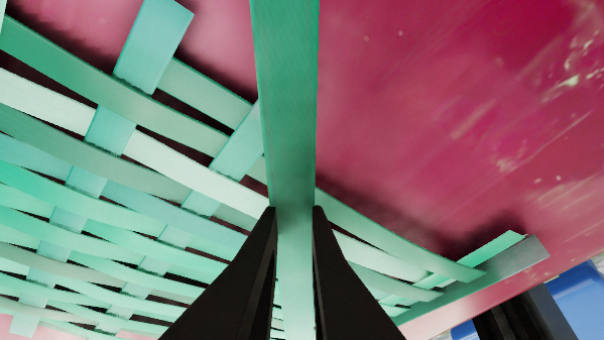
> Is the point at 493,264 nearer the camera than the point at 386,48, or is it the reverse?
The point at 386,48
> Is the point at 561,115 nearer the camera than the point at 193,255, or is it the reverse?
The point at 561,115
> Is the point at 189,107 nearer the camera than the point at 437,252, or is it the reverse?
The point at 189,107
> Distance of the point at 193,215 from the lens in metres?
0.175 meters
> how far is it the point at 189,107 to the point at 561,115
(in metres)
0.163 meters
